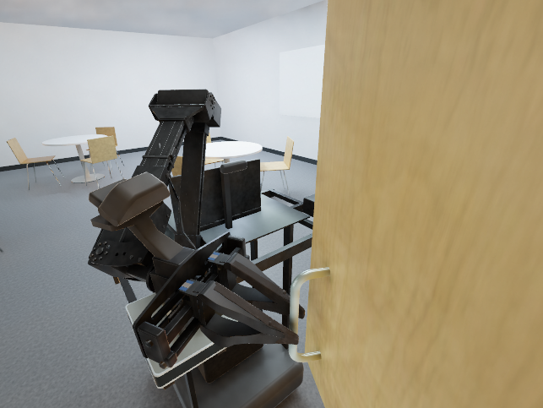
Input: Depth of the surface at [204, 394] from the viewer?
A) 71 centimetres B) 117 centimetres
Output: B)
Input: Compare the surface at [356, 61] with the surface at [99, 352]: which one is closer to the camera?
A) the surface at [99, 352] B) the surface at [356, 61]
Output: B)
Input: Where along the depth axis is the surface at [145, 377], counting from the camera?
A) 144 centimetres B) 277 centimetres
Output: A)
